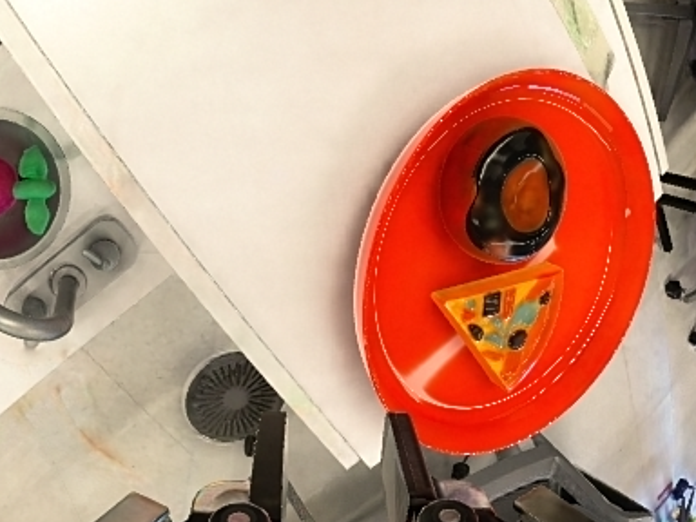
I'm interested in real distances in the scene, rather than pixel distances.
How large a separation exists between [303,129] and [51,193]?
0.40 meters

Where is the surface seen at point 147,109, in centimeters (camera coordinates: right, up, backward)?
(-6.5, 5.0, -16.7)

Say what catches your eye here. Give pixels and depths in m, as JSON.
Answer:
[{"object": "orange toy pizza slice", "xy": [513, 323], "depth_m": 0.240}]

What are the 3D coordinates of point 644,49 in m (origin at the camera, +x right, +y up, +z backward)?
(0.902, 0.633, -1.408)

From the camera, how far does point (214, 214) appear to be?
18.7cm

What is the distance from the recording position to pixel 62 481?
1020mm

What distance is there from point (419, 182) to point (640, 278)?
6.13 inches

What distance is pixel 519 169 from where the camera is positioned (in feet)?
0.68

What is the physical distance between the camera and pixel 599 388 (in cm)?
175.1

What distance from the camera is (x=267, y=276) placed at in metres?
0.20

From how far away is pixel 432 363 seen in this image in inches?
9.70

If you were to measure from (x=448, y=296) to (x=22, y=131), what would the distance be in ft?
1.50

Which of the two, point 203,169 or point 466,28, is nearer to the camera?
point 203,169

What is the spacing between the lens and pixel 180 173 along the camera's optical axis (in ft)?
0.58

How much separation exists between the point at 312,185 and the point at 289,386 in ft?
0.27

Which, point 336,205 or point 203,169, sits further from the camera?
point 336,205

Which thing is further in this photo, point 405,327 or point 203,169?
point 405,327

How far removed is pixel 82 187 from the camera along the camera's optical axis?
49.5cm
